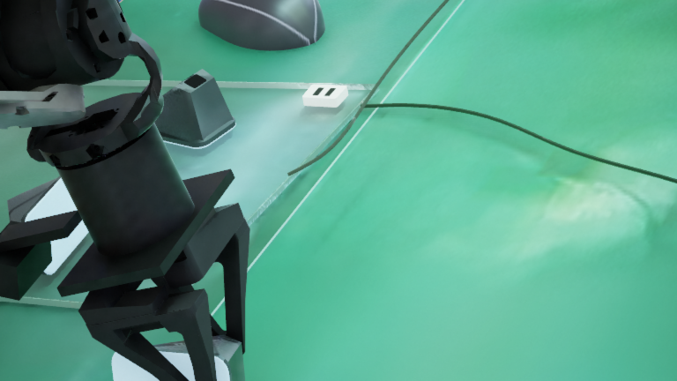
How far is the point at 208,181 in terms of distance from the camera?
43.82 inches

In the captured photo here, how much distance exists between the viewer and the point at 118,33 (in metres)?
1.031

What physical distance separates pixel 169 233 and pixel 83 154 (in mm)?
64

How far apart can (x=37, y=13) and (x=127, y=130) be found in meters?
0.076

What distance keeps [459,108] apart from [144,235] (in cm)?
41.6

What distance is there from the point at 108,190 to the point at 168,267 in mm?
51

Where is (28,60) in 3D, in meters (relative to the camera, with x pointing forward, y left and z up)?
(1.023, 0.156, 0.066)

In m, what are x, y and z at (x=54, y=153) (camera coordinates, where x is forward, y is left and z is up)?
(1.047, 0.147, 0.019)

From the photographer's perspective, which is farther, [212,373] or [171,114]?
[171,114]

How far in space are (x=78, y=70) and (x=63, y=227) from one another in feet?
0.371

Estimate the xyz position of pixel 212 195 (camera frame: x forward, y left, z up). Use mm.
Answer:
(1093, 68, -3)

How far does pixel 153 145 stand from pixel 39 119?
6.3 centimetres

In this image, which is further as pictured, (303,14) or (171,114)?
(303,14)

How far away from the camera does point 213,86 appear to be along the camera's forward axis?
1445 mm

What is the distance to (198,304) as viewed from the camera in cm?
105.4

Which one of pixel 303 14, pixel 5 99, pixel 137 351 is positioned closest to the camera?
pixel 5 99

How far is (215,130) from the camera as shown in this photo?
144.7 centimetres

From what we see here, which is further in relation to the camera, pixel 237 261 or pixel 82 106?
pixel 237 261

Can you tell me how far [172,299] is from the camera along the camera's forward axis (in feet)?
3.497

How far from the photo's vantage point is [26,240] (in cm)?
110.7

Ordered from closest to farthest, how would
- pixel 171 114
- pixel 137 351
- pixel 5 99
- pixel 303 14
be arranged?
pixel 5 99 < pixel 137 351 < pixel 171 114 < pixel 303 14

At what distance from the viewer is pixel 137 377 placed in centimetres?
111.6

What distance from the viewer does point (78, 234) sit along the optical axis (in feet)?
4.415
